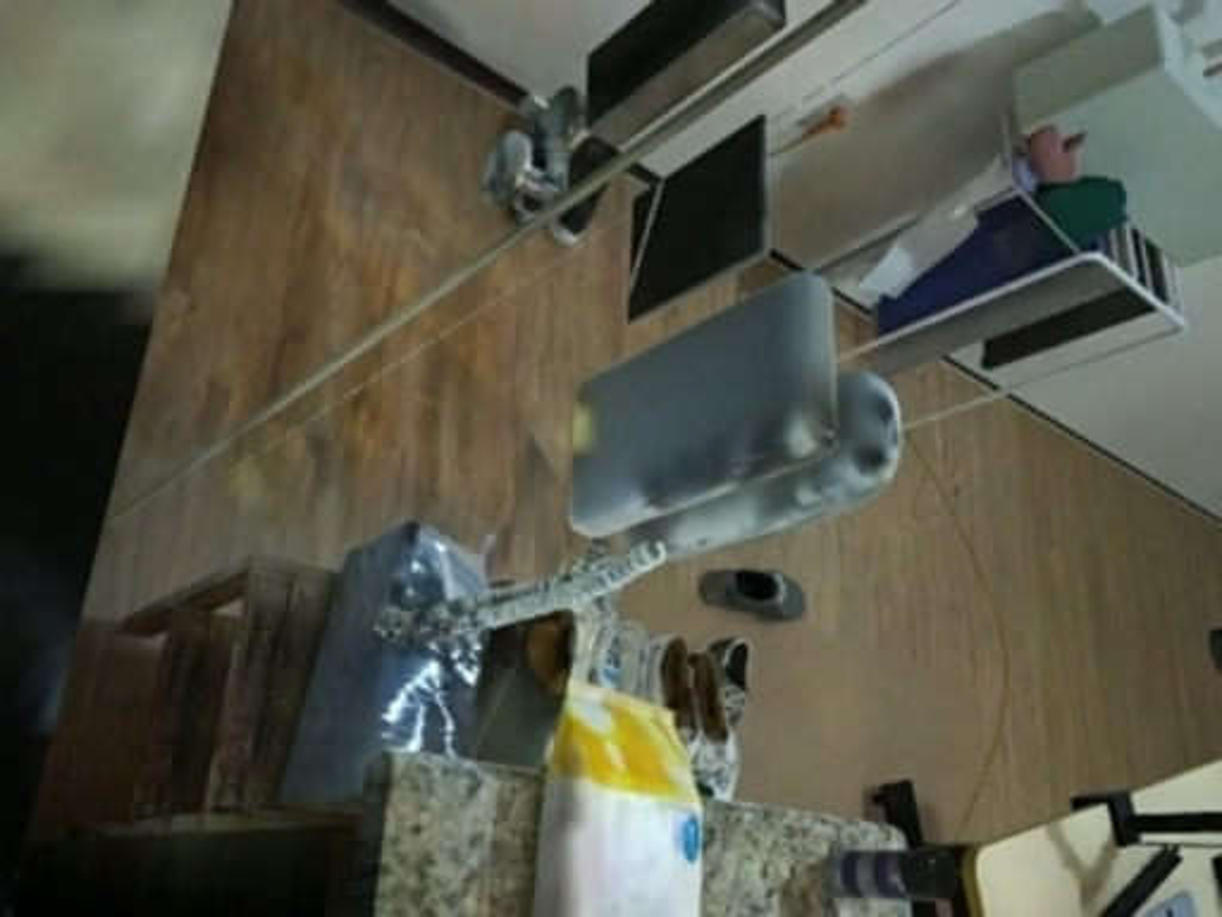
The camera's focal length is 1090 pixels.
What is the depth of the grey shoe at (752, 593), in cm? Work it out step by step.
Real size: about 11.0 cm
Edges: (750, 620), (755, 568)
Apparent size = sqrt((755 - 750)^2 + (620 - 568)^2) = 52 px
Depth = focal length * real size / apparent size = 1090 * 11.0 / 52 = 230.6 cm
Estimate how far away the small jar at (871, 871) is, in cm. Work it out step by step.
Real size: about 4.3 cm
Edges: (871, 850), (871, 900)
Apparent size = 900 - 850 = 50 px
Depth = focal length * real size / apparent size = 1090 * 4.3 / 50 = 93.7 cm
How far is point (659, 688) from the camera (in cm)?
140.0
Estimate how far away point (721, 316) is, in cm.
59.5
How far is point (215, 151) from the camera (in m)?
1.772
